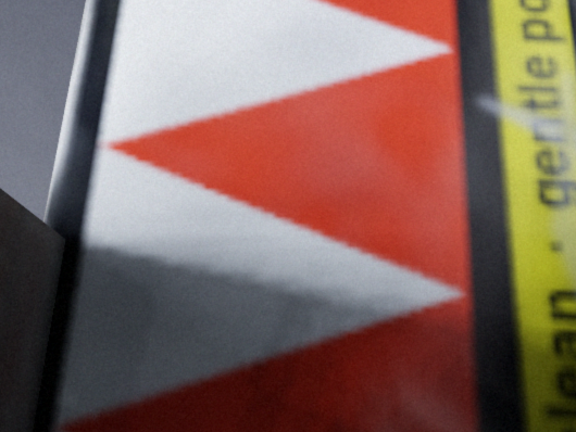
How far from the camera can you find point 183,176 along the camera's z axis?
0.06 metres

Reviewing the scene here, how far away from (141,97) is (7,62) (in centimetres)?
21.2

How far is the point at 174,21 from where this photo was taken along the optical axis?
67mm

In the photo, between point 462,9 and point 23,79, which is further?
point 23,79

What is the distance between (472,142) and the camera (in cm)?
6.2

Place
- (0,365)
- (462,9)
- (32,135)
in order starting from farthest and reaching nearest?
(32,135) → (462,9) → (0,365)

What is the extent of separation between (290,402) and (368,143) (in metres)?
0.02

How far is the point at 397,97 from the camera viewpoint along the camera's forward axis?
0.210ft

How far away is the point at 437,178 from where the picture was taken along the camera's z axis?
2.40 inches

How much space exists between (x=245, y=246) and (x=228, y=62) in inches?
0.56

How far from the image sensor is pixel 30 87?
0.26 metres

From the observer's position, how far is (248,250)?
0.06 m

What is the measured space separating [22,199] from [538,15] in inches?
8.08

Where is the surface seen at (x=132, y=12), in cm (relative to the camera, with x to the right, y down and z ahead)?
(-1.1, -1.4, 6.7)

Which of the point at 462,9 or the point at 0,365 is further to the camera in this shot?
the point at 462,9

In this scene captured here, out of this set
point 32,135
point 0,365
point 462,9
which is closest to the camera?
point 0,365

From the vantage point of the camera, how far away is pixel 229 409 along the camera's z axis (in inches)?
2.10

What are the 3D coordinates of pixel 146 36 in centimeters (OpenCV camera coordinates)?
(-1.0, -1.2, 6.6)

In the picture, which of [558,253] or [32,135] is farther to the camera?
[32,135]

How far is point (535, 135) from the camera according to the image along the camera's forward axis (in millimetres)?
63

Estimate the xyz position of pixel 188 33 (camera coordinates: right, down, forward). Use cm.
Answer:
(-0.7, -1.3, 6.6)

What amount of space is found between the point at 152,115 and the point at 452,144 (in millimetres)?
20
